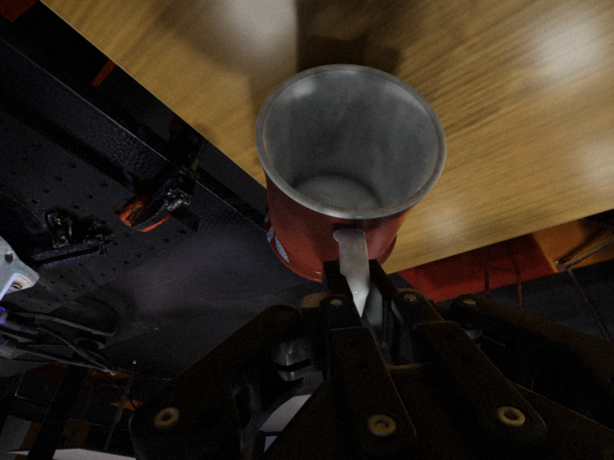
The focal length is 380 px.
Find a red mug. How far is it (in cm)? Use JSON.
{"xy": [335, 178], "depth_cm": 27.2}
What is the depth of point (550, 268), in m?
1.738
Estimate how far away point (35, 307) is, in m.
0.528
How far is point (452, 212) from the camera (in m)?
0.326
